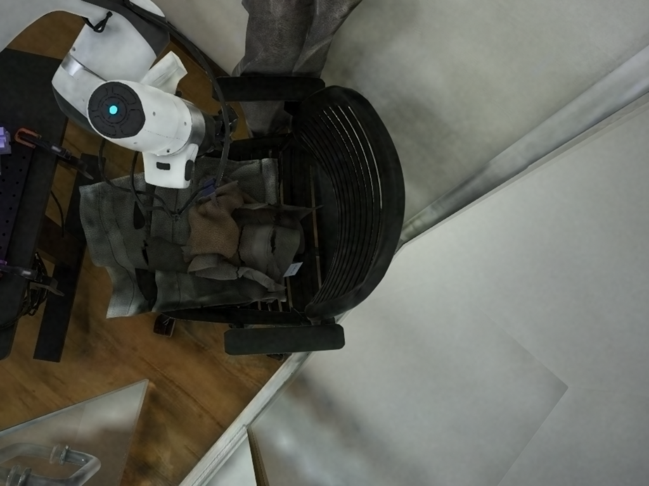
[request] pixel 411,51 further from lens than the black chair at pixel 336,222
(yes/no)
[reply] no
[request] Is pixel 508,102 nearer the camera than the small towel at pixel 253,236 is? (yes/no)
[reply] yes
[request] Camera distance of pixel 198,95? [feet] Round it. Digits only.
[reply] 7
[request] camera to pixel 321,25 longer than camera to pixel 307,274? (yes/no)
[reply] no
[request] How far off is pixel 307,274 from pixel 411,51? [feet] Round it. Digits only.
[reply] 2
[request] If I'm looking through this camera, how far away is pixel 197,454? [feet] Round it. Digits only.
[reply] 6
